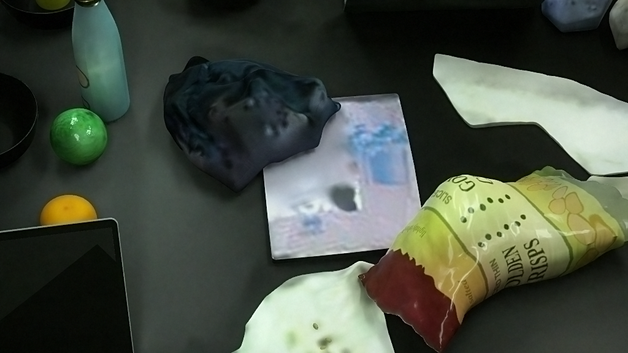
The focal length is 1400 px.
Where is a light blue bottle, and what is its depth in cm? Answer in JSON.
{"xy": [100, 97], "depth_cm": 202.4}
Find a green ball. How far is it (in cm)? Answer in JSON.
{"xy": [69, 129], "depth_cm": 196.4}
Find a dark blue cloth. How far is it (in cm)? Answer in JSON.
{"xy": [237, 125], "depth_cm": 194.0}
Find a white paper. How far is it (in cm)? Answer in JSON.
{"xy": [588, 136], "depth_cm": 204.3}
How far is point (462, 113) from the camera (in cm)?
207.2
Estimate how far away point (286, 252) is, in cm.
190.4
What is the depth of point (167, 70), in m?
2.140
